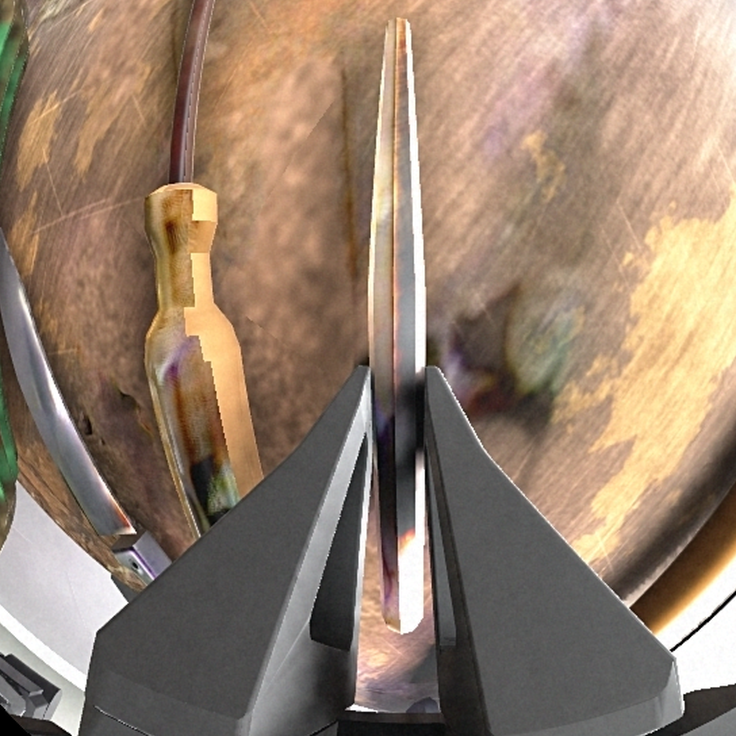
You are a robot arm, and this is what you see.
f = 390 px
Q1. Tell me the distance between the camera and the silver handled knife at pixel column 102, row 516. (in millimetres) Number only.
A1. 137

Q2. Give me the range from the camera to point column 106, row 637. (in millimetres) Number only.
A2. 27

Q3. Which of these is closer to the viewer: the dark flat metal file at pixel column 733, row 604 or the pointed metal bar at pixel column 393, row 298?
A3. pointed metal bar

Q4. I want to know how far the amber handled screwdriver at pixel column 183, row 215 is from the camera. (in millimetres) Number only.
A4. 83

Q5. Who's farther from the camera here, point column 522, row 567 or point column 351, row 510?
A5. point column 351, row 510

